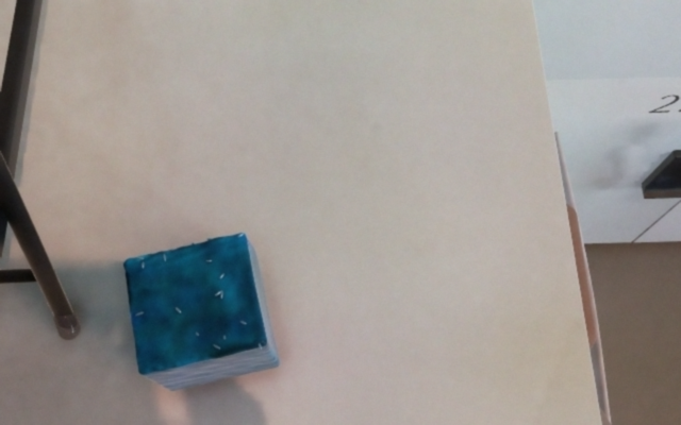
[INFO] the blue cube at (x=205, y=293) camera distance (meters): 0.32
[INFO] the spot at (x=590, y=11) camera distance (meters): 0.58
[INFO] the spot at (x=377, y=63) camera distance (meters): 0.43
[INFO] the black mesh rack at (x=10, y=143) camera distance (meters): 0.32
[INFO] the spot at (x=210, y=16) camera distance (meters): 0.45
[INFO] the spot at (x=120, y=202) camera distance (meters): 0.40
